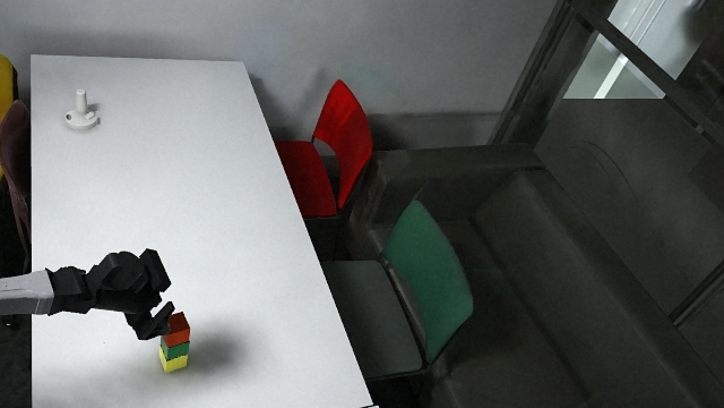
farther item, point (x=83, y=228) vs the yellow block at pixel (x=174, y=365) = point (x=83, y=228)
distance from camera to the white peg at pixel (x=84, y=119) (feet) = 6.5
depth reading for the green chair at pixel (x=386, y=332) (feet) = 6.9
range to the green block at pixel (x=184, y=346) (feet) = 4.7
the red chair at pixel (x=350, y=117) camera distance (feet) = 8.0
